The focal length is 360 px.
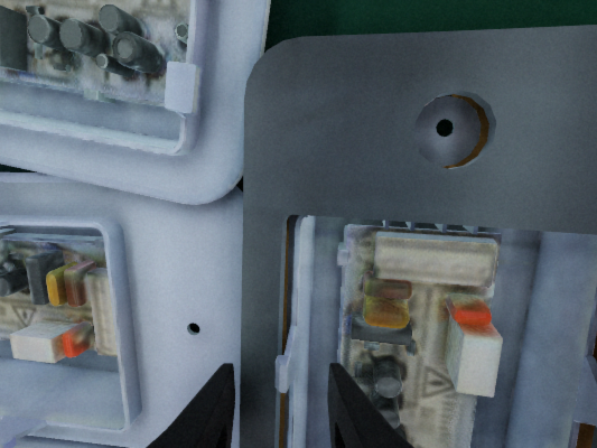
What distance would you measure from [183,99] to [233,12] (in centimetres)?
2.7

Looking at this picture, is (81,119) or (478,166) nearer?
(478,166)

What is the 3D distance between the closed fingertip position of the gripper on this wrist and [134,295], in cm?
5.6

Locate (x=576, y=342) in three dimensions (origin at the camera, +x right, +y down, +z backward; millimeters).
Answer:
(71, 30, -93)

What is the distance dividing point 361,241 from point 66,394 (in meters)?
0.13

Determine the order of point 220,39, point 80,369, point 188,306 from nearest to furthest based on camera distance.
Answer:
point 220,39 < point 188,306 < point 80,369

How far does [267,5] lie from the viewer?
0.09 meters

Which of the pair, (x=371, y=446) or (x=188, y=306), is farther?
(x=188, y=306)

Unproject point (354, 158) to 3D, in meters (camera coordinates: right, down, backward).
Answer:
(0.013, -0.015, -0.084)

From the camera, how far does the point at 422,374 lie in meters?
0.12

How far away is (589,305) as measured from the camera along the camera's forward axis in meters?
0.09

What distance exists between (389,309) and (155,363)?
0.269ft

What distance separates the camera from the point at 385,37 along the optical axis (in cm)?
7.8

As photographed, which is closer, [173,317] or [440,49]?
[440,49]

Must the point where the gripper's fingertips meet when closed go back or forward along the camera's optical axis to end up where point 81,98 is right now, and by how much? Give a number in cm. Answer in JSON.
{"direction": "forward", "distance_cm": 2.6}

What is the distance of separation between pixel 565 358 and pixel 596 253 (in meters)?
0.03

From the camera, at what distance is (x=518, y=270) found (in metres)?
0.12

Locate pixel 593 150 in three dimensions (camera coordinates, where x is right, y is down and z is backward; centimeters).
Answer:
(6.0, -1.5, -7.4)

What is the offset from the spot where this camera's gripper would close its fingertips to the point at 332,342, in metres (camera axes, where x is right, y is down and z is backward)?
(0.017, -0.001, -0.030)

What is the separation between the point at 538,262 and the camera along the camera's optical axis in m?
0.11

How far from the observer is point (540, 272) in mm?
112

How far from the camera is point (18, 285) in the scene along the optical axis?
0.14 m

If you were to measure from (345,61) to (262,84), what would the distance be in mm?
20

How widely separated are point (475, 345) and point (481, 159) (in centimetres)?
5.3

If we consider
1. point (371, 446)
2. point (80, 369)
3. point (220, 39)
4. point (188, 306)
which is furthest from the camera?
point (80, 369)

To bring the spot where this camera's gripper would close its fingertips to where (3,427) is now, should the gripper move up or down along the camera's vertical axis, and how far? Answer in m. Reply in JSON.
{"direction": "down", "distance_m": 0.026}

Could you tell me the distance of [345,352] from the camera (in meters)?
0.12
